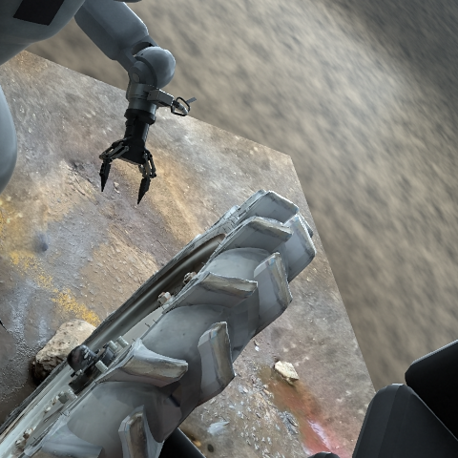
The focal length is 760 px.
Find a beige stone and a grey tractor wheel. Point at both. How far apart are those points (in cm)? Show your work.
Beige stone: pixel (286, 370), depth: about 246.0 cm
Grey tractor wheel: pixel (96, 411), depth: about 92.4 cm
Offset in the image plane: about 59.9 cm
Depth offset = 246.0 - 92.4 = 153.6 cm
Distance = sqrt(offset in the image plane^2 + depth offset^2) = sqrt(59.9^2 + 153.6^2) = 164.9 cm
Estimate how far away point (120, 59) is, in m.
1.678
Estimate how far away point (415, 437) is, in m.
1.141
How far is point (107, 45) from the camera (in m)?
1.679
